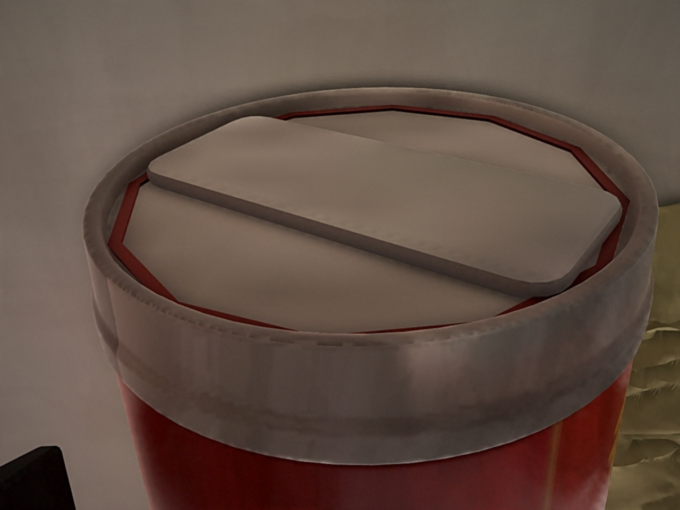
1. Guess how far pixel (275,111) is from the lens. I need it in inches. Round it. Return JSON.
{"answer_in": 4}
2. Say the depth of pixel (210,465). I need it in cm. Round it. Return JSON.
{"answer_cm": 7}
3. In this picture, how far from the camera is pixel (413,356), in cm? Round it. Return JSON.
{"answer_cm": 6}
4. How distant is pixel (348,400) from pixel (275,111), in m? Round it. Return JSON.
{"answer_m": 0.06}
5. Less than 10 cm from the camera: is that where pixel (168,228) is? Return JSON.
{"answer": true}
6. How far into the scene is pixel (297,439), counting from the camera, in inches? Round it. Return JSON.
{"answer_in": 3}
